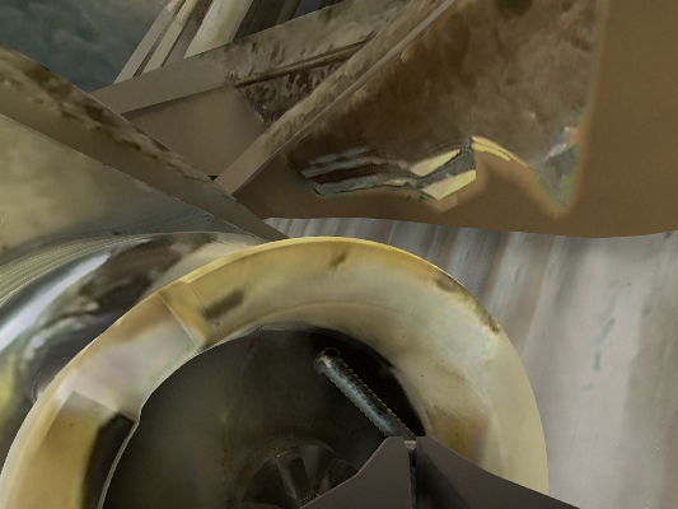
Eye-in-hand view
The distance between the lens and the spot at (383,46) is 316 millimetres.
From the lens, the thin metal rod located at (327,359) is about 130 millimetres away.
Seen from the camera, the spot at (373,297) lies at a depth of 115 millimetres.
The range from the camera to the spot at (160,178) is 320 millimetres.
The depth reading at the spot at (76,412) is 92 millimetres.
